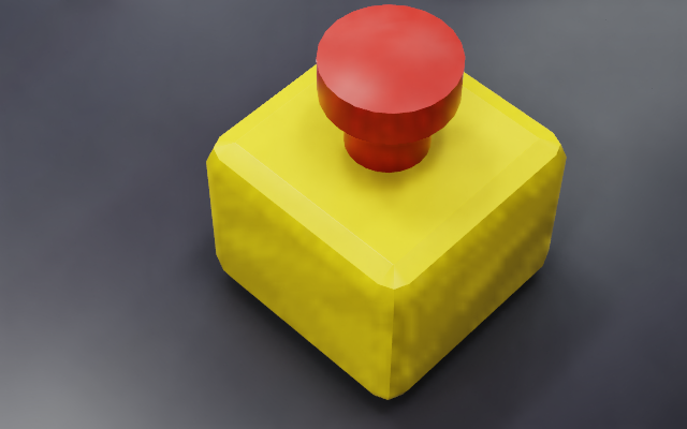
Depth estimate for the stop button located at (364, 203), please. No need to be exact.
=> In this image, the depth of the stop button located at (364, 203) is roughly 40cm.
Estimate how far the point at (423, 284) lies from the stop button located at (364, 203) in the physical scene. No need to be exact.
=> The 3D distance between the stop button located at (364, 203) and the point at (423, 284) comes to 3cm.
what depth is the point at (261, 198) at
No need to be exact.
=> The point at (261, 198) has a depth from the camera of 40cm.
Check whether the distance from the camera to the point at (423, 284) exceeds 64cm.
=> no
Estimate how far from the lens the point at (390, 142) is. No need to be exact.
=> The point at (390, 142) has a depth from the camera of 38cm.
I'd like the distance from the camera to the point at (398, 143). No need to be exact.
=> The z-distance from the camera to the point at (398, 143) is 38cm.
